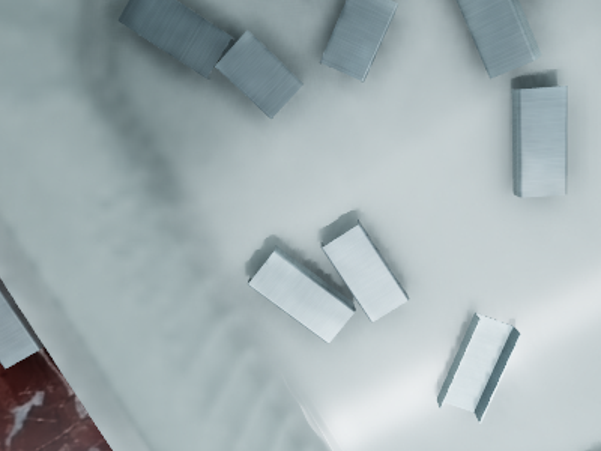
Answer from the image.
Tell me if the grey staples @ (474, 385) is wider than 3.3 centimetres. No
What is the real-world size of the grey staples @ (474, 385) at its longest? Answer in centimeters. 2.9
